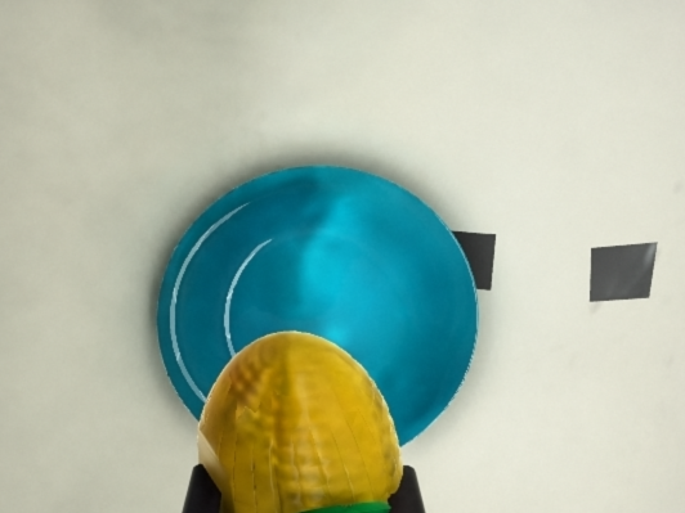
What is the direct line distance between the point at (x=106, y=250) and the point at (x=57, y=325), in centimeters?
3.0
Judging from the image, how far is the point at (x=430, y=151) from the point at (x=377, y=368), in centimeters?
7.0
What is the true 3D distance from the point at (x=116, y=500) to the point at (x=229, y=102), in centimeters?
14.1
